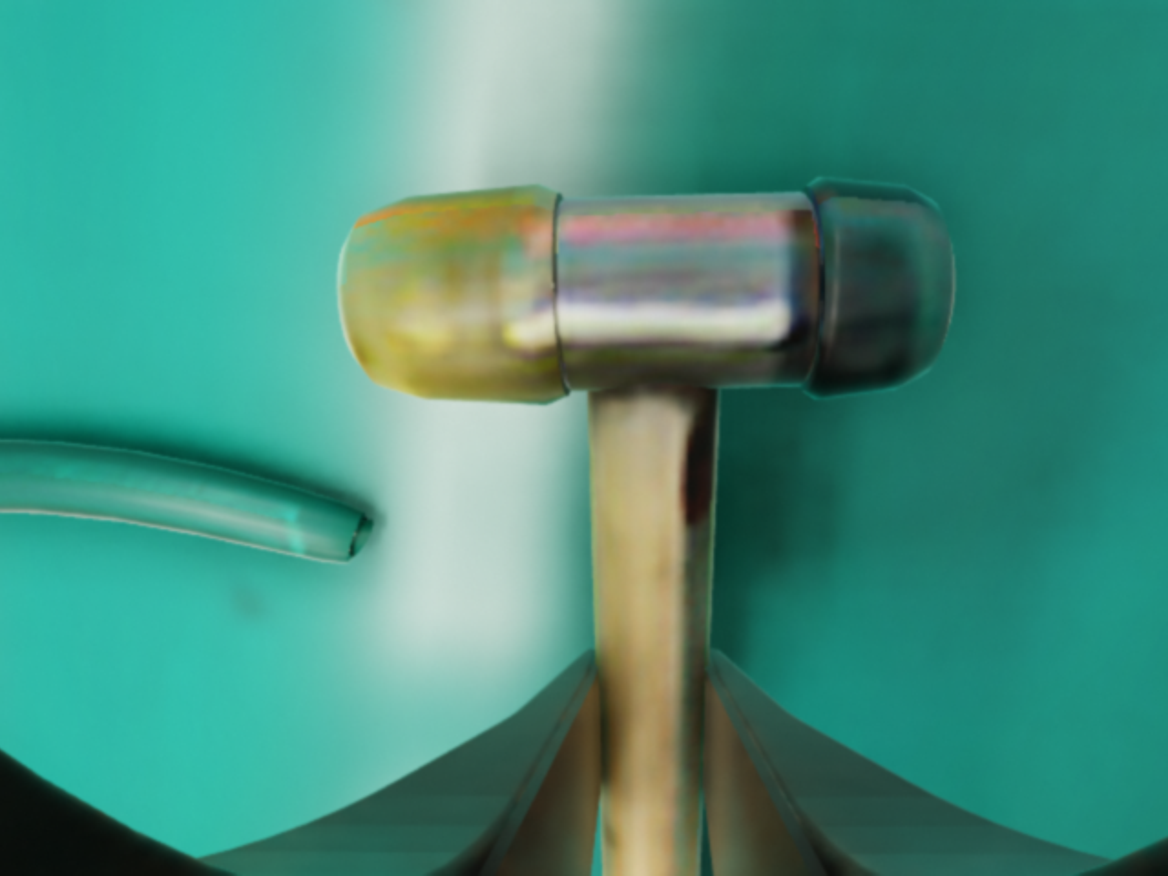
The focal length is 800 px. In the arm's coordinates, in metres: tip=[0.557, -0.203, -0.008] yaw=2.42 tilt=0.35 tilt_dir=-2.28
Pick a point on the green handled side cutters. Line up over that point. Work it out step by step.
Green handled side cutters: at (112, 488)
Spot straight below the gripper: (647, 596)
Offset right in the image ≈ -0.083 m
Offset up in the image ≈ 0.027 m
Image right, in the arm's axes = (cos(yaw), sin(yaw)) = (cos(2.42), sin(2.42)) = (-0.751, 0.661)
Image up, in the arm's axes = (-sin(yaw), cos(yaw)) = (-0.661, -0.751)
Move = offset right × image right + offset up × image up = -0.083 × (-0.751, 0.661) + 0.027 × (-0.661, -0.751) = (0.044, -0.075) m
Target = tip + move = (0.557, -0.203) + (0.044, -0.075) = (0.601, -0.278) m
Distance to move = √(0.044² + (-0.075)²) = 0.087 m
Lined up before moving (within 0.02 m)? 0.087 ≥ 0.02, so no
